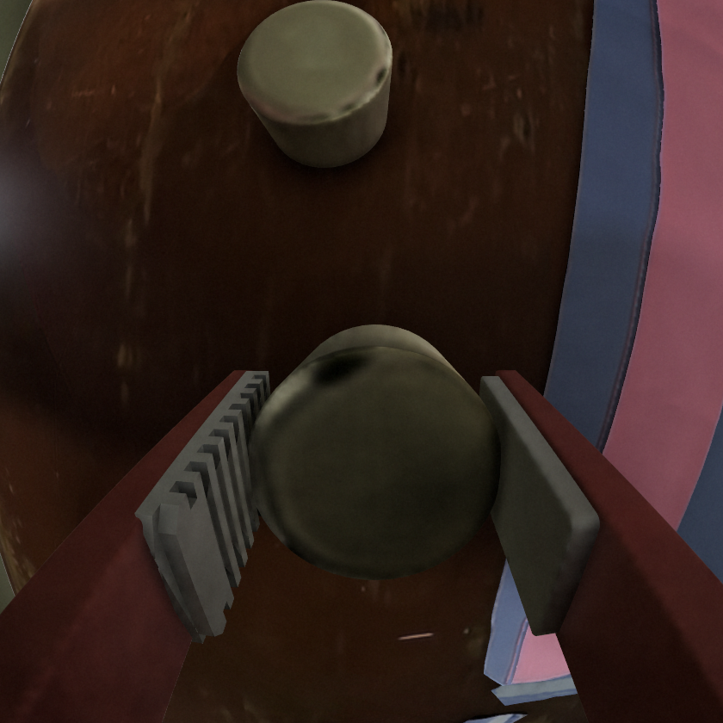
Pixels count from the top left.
Is it the small cylinder @ (389, 480) or the pink strip @ (678, 436) that's closer to the camera?
The small cylinder is closer.
Is it the blue fabric @ (622, 46) or the cream thread spool @ (334, 118) that's closer to the camera?
The cream thread spool is closer.
Is it the point at (605, 199) or the point at (313, 391) that's closer to the camera?
The point at (313, 391) is closer.
Is it the point at (2, 581) or the point at (596, 274) that's closer to the camera?
The point at (596, 274) is closer.
Estimate the camera's range to the point at (154, 274).
The point at (154, 274) sits about 12.9 centimeters away.
If I'm looking through this camera, how far away is the point at (230, 5)?
Maybe 11.1 centimeters.
